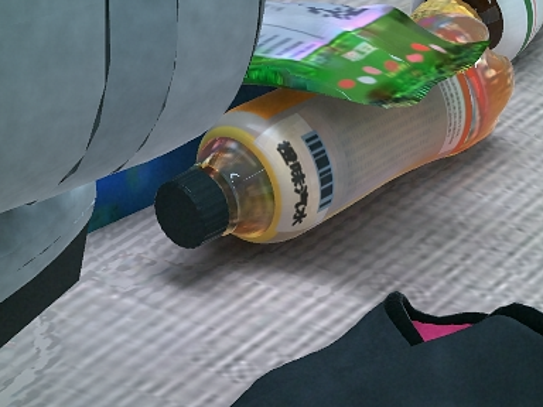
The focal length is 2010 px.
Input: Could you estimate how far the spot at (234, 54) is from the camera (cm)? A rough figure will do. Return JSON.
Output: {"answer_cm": 43}
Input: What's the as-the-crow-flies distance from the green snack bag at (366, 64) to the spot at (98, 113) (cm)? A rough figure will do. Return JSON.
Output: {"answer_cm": 46}
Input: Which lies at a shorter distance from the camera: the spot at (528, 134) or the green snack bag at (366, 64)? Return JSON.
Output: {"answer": "green snack bag at (366, 64)"}
